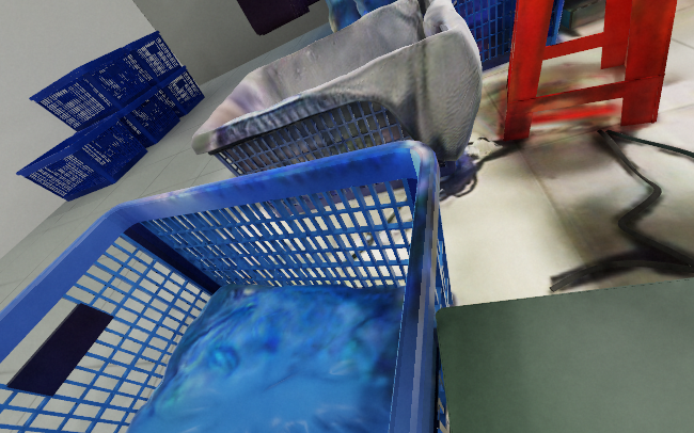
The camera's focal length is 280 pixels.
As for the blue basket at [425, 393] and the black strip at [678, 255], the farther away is the black strip.
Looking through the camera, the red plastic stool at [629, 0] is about 0.836 meters away.
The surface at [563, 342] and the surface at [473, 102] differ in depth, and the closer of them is the surface at [563, 342].
